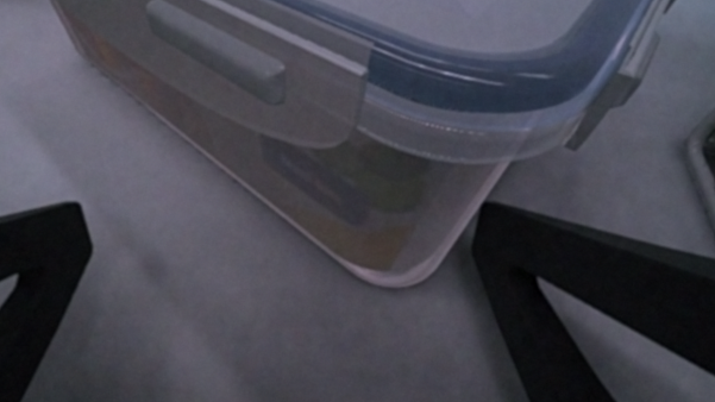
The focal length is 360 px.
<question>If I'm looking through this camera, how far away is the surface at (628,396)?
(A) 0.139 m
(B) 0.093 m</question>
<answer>(B) 0.093 m</answer>
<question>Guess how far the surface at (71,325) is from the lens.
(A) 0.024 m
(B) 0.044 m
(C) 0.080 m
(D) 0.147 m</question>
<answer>(C) 0.080 m</answer>
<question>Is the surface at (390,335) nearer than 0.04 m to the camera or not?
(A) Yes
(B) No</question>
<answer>(B) No</answer>
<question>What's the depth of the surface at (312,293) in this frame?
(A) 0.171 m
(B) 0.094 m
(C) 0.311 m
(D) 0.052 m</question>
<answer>(B) 0.094 m</answer>
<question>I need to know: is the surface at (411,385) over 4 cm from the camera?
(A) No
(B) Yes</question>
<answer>(B) Yes</answer>
